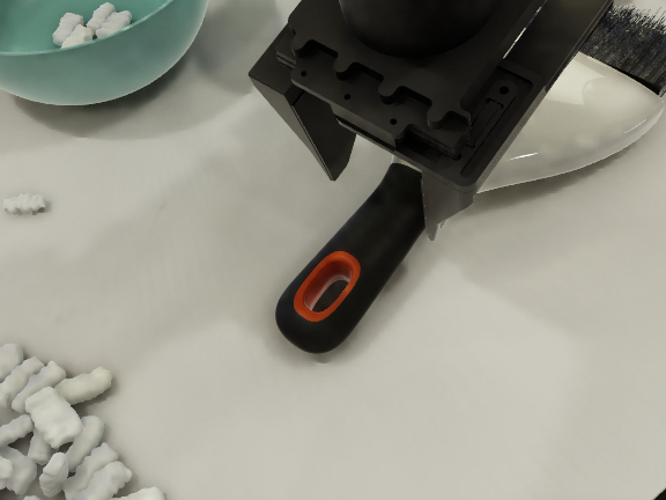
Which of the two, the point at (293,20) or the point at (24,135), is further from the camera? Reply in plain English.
Farther: the point at (24,135)
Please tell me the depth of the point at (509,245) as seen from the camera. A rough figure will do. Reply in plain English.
0.36 metres.
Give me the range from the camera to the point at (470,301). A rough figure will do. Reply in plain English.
It's roughly 0.35 metres from the lens.
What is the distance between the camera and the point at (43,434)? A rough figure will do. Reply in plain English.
Approximately 0.31 metres.
